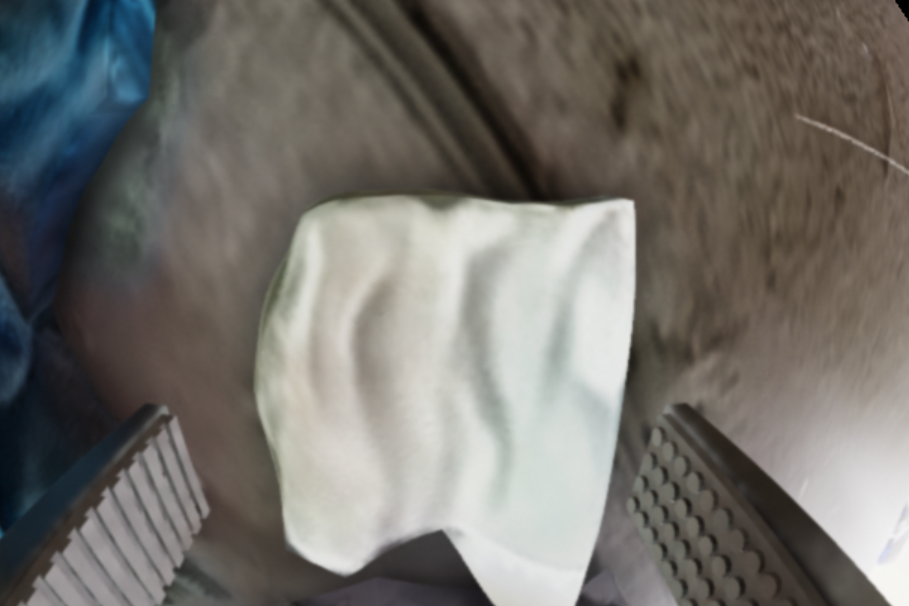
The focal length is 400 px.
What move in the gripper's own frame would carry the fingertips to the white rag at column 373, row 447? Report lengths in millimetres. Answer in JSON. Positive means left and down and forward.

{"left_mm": 9, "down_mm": 8, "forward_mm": 9}

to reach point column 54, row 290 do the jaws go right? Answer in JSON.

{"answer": false}

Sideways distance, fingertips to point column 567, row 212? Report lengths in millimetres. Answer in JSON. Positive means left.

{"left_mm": -28}

